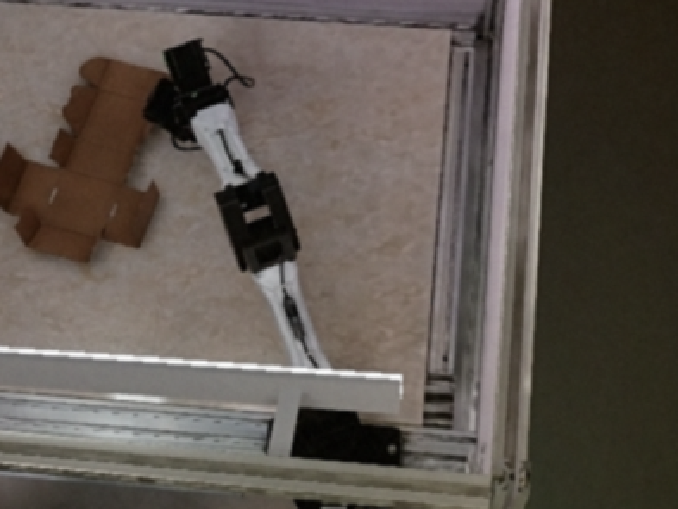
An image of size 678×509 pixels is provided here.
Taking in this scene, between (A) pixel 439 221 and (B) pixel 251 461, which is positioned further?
(A) pixel 439 221

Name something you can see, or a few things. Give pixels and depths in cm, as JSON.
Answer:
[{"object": "brown cardboard box", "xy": [123, 121], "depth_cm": 239.7}]

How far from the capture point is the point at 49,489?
215.1cm

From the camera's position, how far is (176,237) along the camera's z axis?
2.31 metres

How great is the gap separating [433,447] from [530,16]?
0.90m

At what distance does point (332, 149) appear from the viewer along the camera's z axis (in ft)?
7.77

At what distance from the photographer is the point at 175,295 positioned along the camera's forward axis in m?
2.27

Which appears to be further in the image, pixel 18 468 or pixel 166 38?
pixel 166 38

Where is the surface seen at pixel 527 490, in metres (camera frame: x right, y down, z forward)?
(0.162, 0.203, 1.238)

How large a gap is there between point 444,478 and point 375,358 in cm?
97.8

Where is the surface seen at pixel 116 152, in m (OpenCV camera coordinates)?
(-0.368, -0.168, 2.373)

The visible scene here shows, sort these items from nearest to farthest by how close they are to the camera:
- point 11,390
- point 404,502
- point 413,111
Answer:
point 404,502, point 11,390, point 413,111

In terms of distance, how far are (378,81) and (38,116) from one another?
0.57 metres

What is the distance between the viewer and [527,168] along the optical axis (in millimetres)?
1373

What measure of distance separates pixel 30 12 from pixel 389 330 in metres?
0.86

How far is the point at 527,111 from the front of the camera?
1397mm

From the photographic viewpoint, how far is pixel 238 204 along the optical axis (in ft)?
6.45

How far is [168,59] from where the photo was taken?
2185 mm
